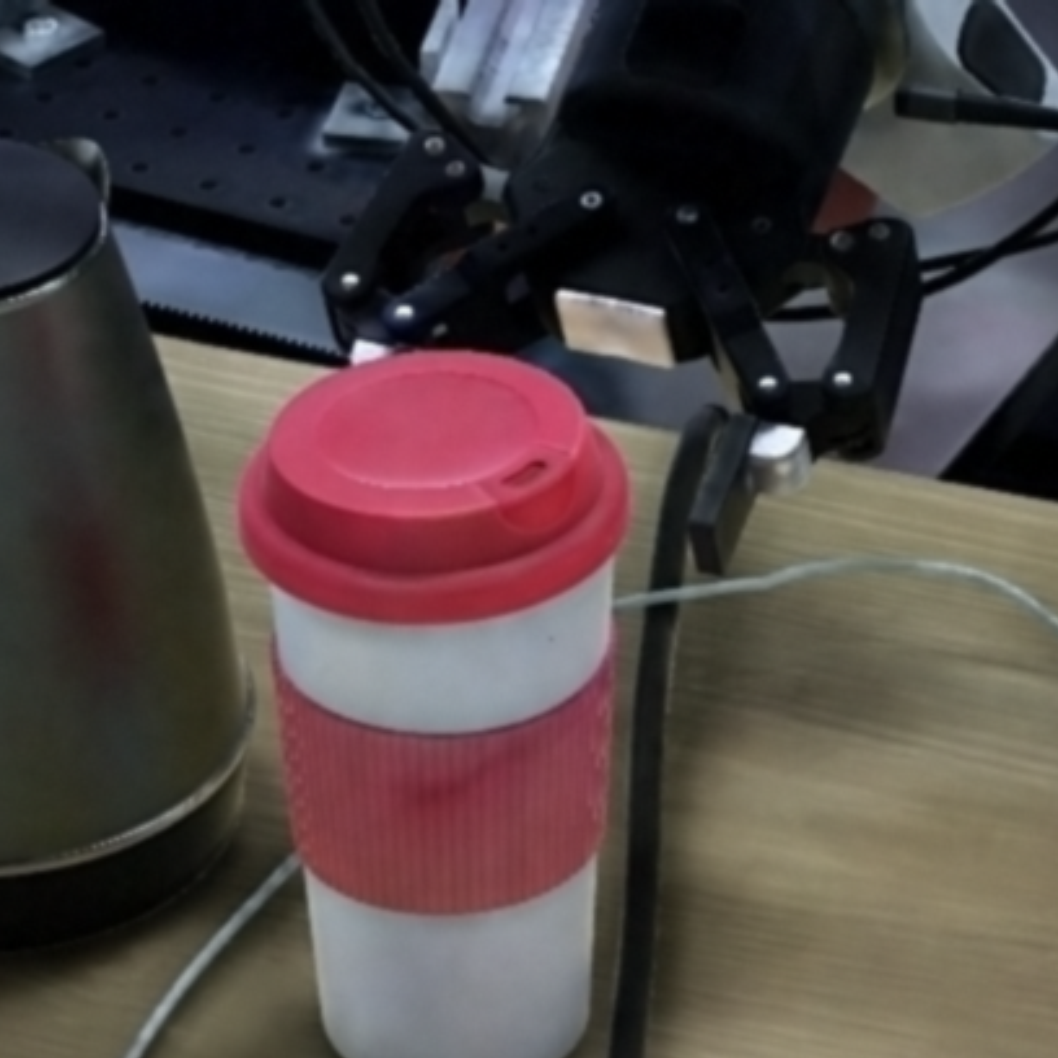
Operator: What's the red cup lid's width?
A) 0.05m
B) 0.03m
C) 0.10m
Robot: C) 0.10m
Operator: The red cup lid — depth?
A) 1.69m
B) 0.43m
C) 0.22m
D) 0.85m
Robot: A) 1.69m
